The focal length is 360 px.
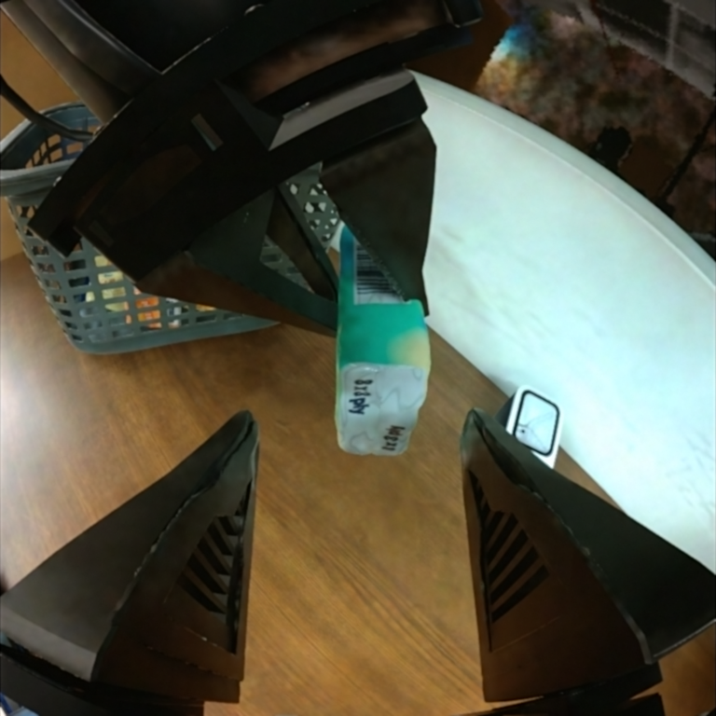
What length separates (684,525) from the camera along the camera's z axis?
0.398 meters

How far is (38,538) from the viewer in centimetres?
23.3

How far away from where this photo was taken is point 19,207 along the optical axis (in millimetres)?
403

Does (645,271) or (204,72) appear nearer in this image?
(204,72)

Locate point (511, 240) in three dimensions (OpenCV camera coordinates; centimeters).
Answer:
(22.2, -17.0, 47.5)

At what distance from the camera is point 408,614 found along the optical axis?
12.25 inches

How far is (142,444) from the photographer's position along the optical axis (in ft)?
1.139

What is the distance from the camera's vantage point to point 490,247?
0.502 m

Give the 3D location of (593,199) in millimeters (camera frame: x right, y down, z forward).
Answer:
(304, -204, 369)

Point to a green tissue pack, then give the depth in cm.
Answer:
[390,381], 9.4 cm

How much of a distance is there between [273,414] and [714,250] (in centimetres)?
62.3

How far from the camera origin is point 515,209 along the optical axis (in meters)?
0.450

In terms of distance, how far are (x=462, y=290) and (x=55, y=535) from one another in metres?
0.643

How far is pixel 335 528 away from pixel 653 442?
48.5 centimetres

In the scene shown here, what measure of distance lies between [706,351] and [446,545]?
1.409 ft

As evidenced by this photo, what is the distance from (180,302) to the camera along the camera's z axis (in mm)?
379

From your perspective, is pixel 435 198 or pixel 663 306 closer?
pixel 663 306

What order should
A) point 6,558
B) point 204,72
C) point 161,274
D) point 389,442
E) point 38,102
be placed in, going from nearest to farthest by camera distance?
point 204,72, point 161,274, point 389,442, point 6,558, point 38,102
